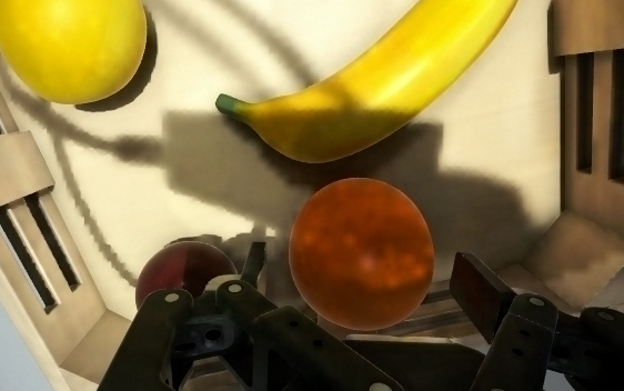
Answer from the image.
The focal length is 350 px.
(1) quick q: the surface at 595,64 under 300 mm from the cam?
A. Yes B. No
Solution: A
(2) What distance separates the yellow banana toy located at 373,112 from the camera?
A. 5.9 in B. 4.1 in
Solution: A
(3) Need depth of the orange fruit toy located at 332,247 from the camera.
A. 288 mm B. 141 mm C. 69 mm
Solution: B
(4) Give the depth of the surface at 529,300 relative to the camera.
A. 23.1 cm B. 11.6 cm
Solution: B
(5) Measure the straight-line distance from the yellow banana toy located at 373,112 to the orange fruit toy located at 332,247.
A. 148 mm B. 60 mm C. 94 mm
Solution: B
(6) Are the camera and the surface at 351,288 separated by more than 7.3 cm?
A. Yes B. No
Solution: A
